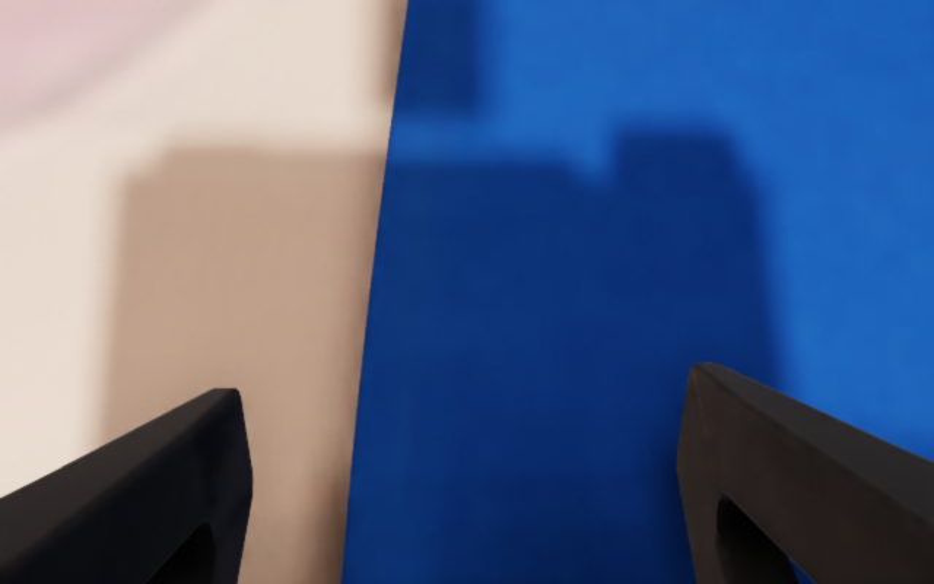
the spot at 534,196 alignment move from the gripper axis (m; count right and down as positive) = +0.01, -0.01
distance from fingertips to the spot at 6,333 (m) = 0.09
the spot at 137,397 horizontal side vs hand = left
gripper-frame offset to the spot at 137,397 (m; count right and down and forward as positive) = -0.05, +0.02, +0.04
